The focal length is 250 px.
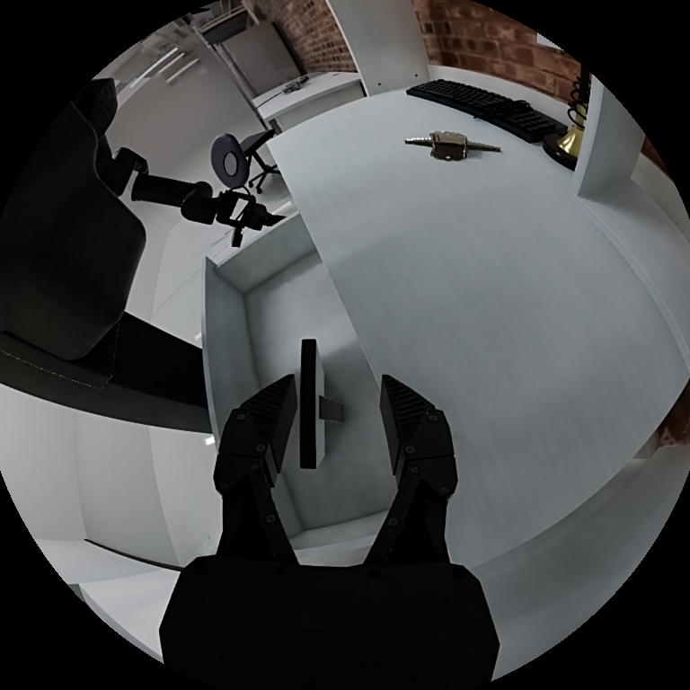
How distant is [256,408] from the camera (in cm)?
13.3

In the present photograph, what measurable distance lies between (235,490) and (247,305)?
512 millimetres

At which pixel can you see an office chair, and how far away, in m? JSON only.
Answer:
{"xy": [224, 160], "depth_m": 1.307}

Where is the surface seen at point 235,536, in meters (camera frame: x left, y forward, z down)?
(0.040, 0.067, 0.070)

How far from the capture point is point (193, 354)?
0.486 m

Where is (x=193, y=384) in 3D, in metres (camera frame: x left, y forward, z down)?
(0.307, 0.446, 0.081)

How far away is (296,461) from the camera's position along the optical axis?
0.382 meters

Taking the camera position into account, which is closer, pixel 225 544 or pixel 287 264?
pixel 225 544

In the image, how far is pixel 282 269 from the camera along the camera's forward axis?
543mm

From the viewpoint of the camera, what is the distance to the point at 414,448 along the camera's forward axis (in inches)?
4.19

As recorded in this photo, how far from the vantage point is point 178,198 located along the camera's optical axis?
479 mm

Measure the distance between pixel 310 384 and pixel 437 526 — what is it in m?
0.199

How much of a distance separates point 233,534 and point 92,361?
12.56 inches

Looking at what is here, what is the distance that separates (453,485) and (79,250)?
1.065 feet

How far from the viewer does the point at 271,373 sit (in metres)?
0.456

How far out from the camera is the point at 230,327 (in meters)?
0.449

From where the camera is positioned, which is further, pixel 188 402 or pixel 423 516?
pixel 188 402

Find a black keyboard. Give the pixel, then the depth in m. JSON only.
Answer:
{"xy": [501, 106], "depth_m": 0.287}

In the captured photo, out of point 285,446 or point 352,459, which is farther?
point 352,459
